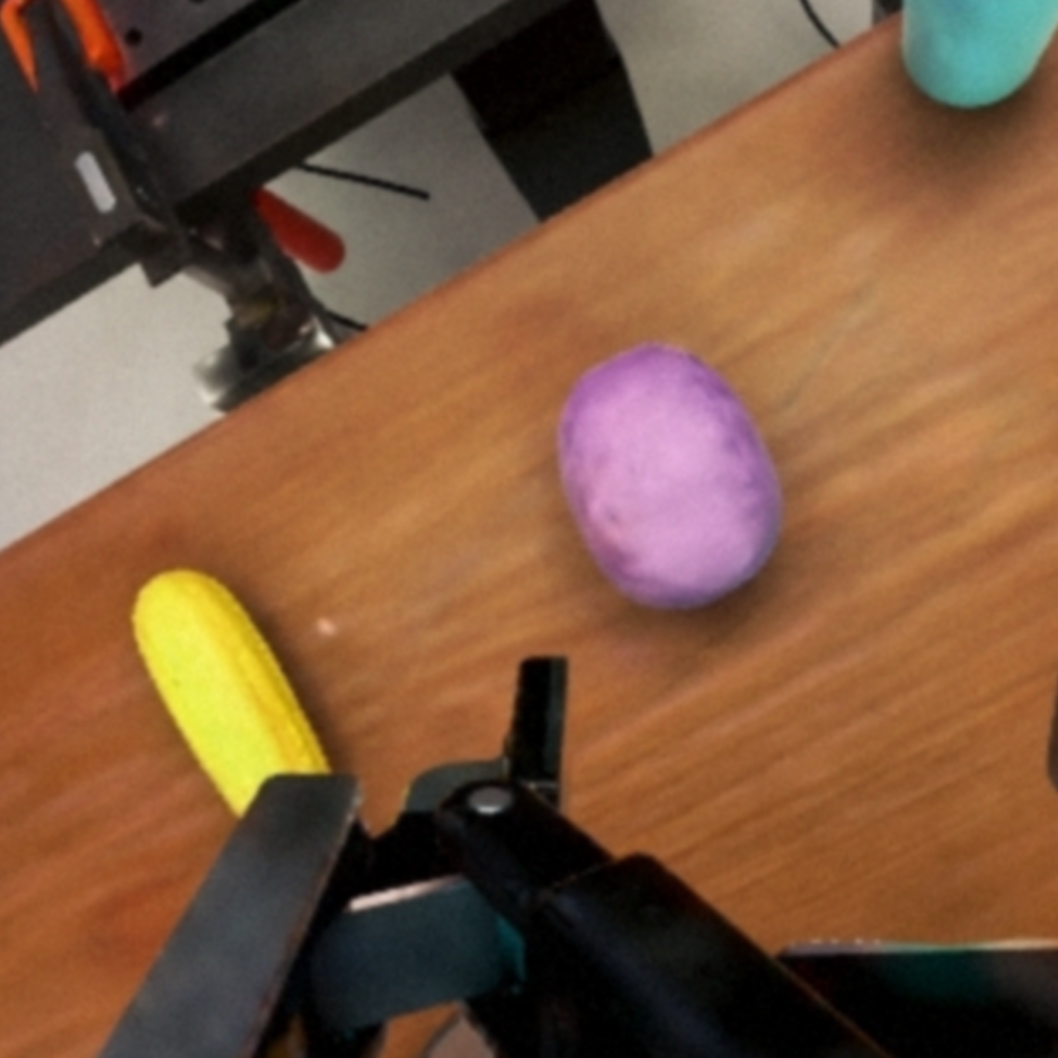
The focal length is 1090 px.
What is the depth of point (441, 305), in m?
0.333
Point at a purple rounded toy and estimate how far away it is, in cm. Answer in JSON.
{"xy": [657, 417], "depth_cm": 26.5}
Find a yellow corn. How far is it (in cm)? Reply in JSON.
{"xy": [238, 681], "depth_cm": 31.0}
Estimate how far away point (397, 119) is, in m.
1.141
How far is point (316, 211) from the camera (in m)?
1.153
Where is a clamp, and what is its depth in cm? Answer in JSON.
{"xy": [82, 99], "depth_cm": 32.8}
